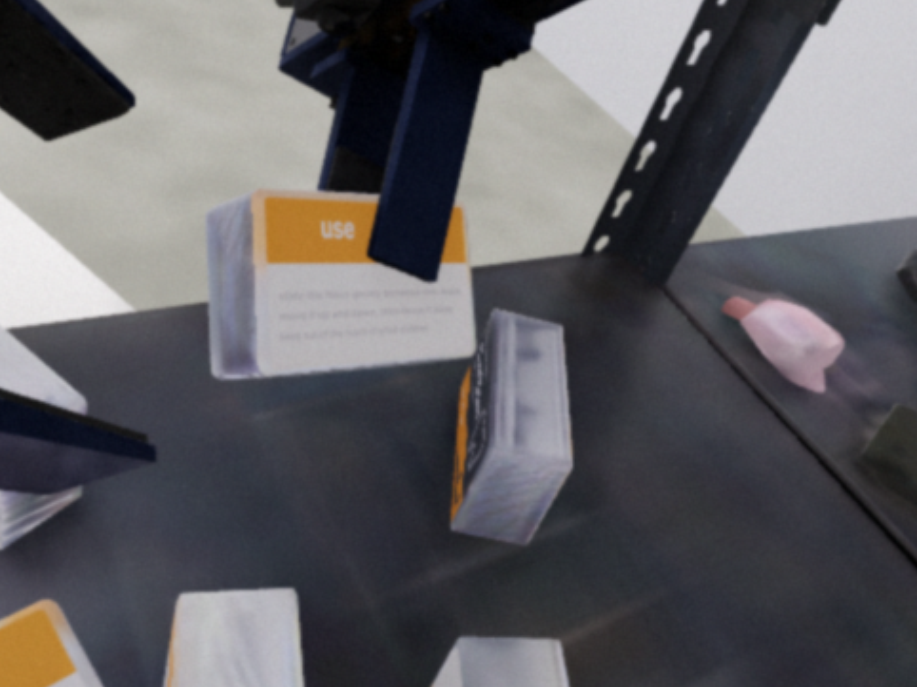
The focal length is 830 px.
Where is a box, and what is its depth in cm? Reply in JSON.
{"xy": [282, 301], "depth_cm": 24.8}
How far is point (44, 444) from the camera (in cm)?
14.7
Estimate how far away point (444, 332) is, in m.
0.29
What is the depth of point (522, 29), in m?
0.29
